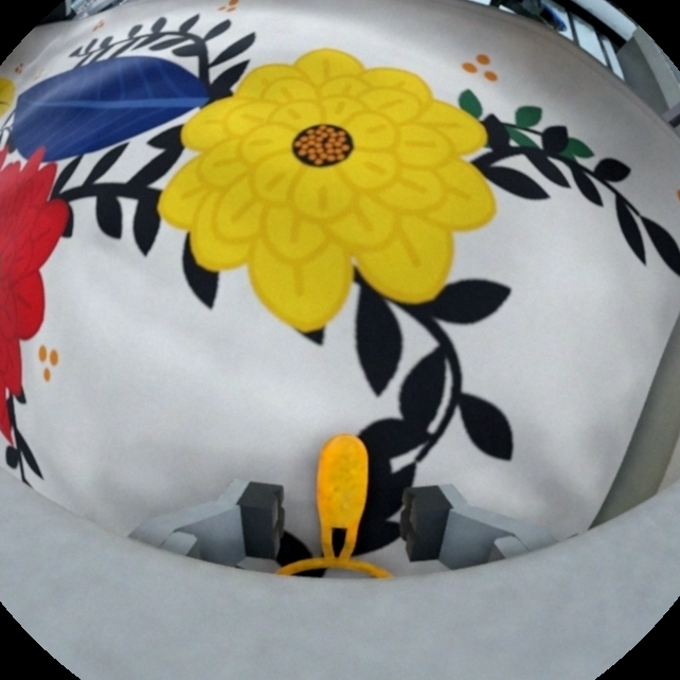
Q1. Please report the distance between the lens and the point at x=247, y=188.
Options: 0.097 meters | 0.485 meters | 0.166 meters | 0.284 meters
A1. 0.097 meters

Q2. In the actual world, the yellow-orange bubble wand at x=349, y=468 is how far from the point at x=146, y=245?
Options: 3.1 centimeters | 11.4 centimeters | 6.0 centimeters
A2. 11.4 centimeters

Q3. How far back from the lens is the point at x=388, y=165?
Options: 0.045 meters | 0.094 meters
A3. 0.094 meters

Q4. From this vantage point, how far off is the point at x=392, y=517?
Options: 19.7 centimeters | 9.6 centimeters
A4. 9.6 centimeters

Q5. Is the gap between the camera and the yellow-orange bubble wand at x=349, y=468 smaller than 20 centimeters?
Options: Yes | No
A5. Yes

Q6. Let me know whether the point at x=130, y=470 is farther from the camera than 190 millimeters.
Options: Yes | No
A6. No

